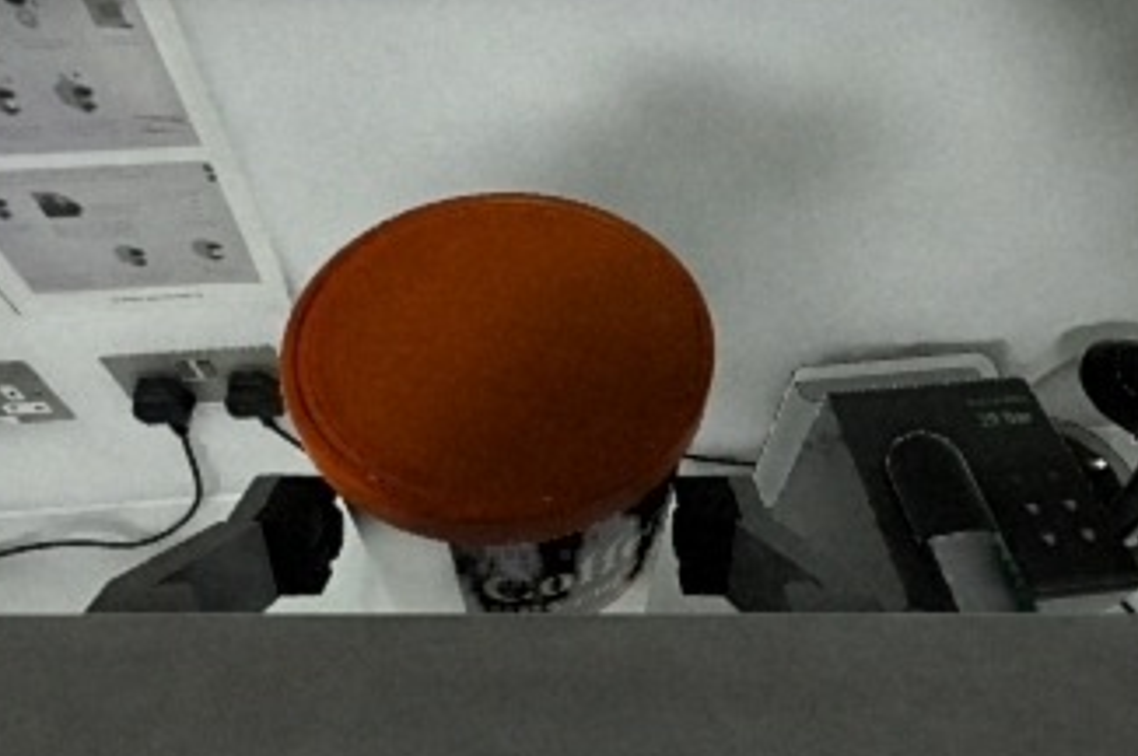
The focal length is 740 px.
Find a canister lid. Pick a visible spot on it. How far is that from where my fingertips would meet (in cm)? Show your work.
Where the fingertips would meet: at (506, 500), depth ≈ 15.1 cm
Canister lid: at (583, 327), depth ≈ 13.1 cm
Forward = object depth - fingertip depth = 13.1 - 15.1 = -2.0 cm
Right of the fingertips ≈ 1.5 cm
Down from the fingertips ≈ -3.3 cm
Distance = sqrt(forward^2 + right^2 + down^2) = sqrt((-2.0)^2 + 1.5^2 + (-3.3)^2) = 4.1 cm
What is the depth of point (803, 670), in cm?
8.9
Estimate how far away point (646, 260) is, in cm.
14.2
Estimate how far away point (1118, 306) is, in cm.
69.9
